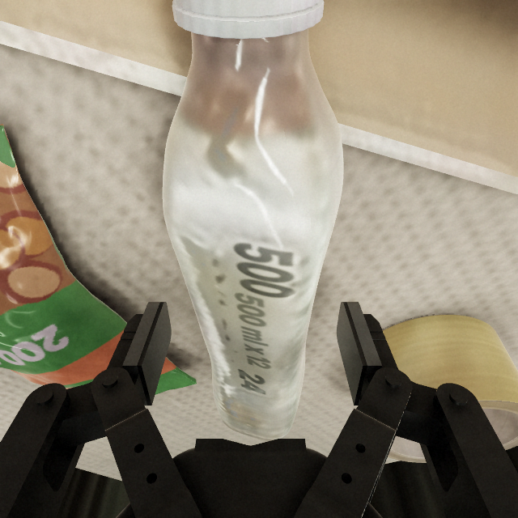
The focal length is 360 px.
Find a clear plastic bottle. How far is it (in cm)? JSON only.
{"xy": [251, 223], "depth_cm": 9.0}
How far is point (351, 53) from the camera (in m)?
0.106
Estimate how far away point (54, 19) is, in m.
0.100
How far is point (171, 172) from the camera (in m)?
0.092
